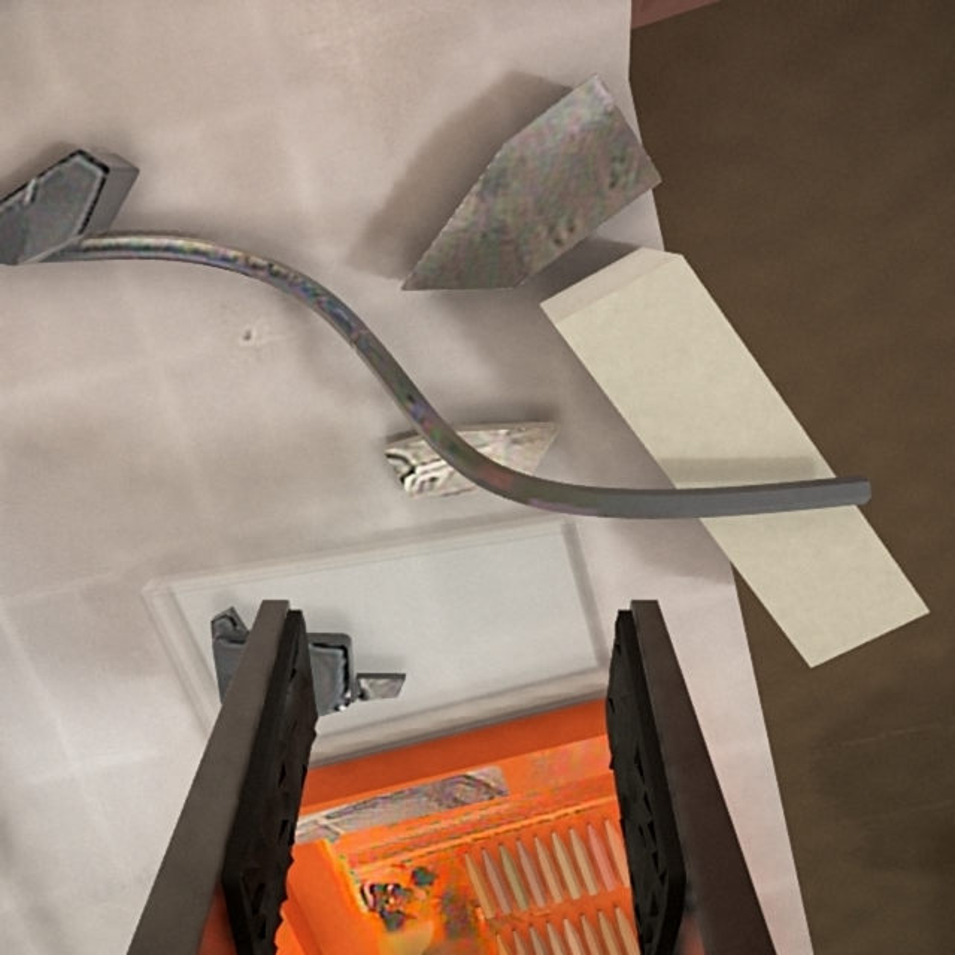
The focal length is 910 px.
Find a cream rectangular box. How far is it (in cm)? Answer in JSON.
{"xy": [625, 333], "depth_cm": 16.4}
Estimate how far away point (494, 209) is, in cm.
17.6
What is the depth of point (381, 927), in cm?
24.1
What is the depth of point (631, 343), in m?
0.165
